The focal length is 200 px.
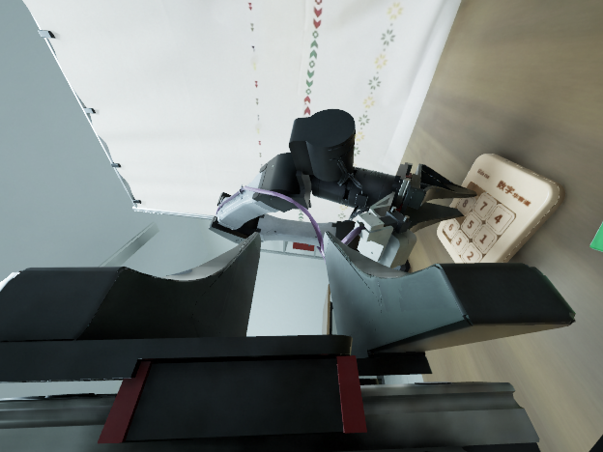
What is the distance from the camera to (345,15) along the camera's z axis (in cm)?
40.6

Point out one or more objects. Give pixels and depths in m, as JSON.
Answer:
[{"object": "beige block", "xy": [484, 234], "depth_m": 0.234}, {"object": "beige puzzle tray", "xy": [502, 180], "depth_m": 0.218}]

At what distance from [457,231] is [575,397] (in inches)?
7.04

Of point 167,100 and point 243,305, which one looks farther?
point 167,100

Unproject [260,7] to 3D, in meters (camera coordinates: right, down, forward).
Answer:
(-0.085, -0.463, 0.423)

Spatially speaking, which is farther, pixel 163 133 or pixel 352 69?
pixel 163 133

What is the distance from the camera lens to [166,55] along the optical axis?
0.500 m

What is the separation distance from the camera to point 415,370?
6.8 cm

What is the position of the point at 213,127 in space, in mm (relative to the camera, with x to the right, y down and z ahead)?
(-255, -288, 588)

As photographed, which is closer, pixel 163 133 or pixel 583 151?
pixel 583 151

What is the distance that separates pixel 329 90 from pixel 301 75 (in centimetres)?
7.8

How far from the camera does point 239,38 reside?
469 millimetres

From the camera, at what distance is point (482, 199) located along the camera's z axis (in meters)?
0.242

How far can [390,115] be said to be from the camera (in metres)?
0.500

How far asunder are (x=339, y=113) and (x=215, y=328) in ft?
0.746

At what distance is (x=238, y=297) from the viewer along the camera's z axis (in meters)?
0.101

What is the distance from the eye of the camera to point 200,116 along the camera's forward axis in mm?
577

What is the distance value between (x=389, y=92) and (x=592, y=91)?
0.378 meters
